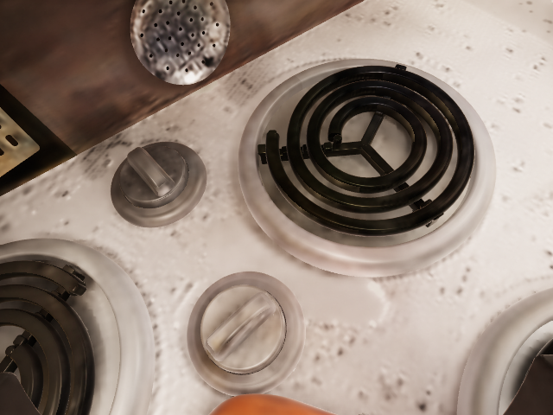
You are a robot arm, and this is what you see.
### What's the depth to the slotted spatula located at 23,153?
About 180 mm

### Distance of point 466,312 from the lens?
About 166 mm

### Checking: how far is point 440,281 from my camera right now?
About 173 mm

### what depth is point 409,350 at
About 161 mm

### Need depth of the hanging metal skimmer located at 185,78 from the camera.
About 202 mm

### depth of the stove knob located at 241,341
About 156 mm

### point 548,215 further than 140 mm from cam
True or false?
True

